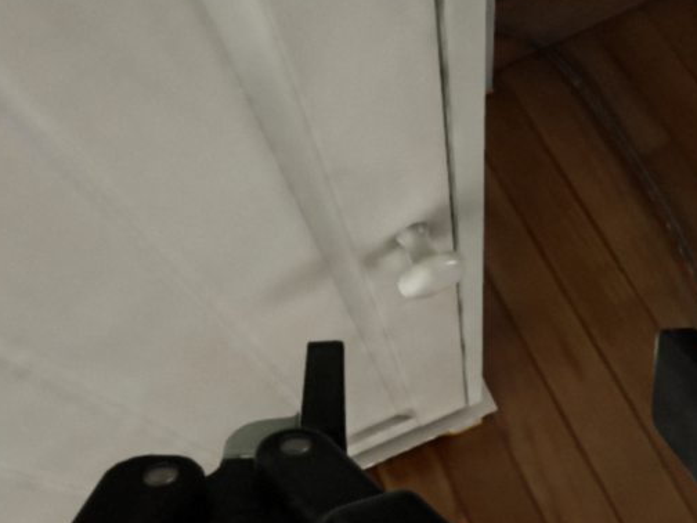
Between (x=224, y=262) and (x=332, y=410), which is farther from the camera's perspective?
(x=224, y=262)

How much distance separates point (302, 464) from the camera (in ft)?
0.369

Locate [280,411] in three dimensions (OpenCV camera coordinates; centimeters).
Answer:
(-4.1, 8.9, 49.1)

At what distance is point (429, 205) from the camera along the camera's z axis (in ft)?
0.993

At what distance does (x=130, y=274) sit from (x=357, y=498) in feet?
0.627

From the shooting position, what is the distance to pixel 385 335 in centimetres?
41.8

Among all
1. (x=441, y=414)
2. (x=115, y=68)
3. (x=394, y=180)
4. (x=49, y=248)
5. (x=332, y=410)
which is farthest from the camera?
(x=441, y=414)

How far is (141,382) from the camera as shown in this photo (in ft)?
1.200

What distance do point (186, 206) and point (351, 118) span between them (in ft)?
0.198

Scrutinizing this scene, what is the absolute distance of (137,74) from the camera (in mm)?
195

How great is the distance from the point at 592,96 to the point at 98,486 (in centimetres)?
81.4

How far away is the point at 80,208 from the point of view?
9.20 inches

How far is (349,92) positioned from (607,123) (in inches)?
26.36

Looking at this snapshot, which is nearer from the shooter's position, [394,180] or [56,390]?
[394,180]

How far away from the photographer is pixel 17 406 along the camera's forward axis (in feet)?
1.102

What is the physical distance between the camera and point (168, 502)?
4.15 inches

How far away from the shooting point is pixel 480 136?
0.268 meters

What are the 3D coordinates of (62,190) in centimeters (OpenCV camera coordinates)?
(-7.7, -1.9, 22.3)

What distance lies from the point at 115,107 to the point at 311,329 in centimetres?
20.5

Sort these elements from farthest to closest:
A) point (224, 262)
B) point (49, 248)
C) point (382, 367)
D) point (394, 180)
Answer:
point (382, 367)
point (224, 262)
point (394, 180)
point (49, 248)

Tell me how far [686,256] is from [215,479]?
71.4 centimetres

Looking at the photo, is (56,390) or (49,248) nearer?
(49,248)

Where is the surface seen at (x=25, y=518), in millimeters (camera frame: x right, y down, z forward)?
(-187, 149, 479)
